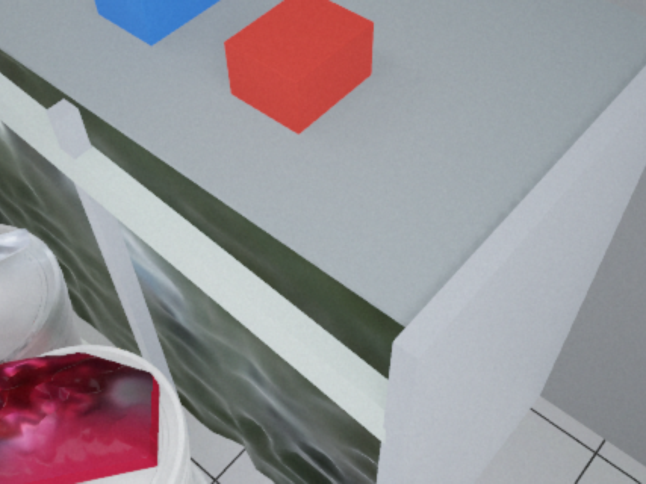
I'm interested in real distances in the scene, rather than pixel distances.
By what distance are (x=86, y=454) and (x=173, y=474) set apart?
0.383 ft

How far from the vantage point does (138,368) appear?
3.800ft

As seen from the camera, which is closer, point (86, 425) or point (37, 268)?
point (86, 425)

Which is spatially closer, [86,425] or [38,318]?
[86,425]

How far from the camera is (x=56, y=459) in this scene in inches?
40.20

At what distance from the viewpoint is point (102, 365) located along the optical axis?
1114mm

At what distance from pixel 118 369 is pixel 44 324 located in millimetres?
180

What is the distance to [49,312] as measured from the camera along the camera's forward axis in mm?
1230

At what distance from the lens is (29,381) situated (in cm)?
109.4

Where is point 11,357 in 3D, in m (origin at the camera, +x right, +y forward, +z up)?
(-0.476, 1.180, -0.177)

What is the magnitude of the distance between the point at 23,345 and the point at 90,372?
165 millimetres

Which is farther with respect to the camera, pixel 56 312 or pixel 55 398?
pixel 56 312

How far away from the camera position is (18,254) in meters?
1.300

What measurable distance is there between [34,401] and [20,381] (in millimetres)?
47

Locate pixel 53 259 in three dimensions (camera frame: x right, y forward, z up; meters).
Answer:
(-0.445, 1.277, -0.029)

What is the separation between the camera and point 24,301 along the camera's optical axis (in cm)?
124.2

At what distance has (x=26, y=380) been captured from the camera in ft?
3.595

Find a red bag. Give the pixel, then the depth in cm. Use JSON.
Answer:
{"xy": [6, 437], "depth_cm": 104.1}
